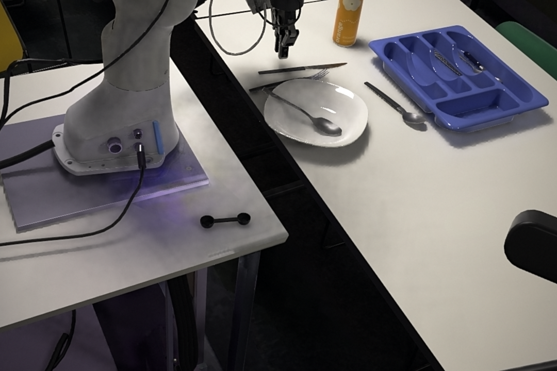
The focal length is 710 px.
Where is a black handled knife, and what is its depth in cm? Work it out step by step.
Pixel: (306, 67)
Edges: (258, 72), (343, 65)
Apparent size = √((343 − 258)² + (72 − 65)²) = 85 px
Physical size ≈ 20.7 cm
Depth = focal length × physical size ÷ apparent size = 710 × 20.7 ÷ 85 = 172.9 cm
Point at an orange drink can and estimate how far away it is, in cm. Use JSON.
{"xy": [341, 36], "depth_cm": 171.1}
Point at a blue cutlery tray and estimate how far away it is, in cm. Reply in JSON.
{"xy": [422, 72], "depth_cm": 168.9}
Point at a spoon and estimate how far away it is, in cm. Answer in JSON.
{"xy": [411, 119], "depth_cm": 154.8}
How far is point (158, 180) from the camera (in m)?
1.268
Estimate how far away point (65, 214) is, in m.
1.182
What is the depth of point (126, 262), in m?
1.139
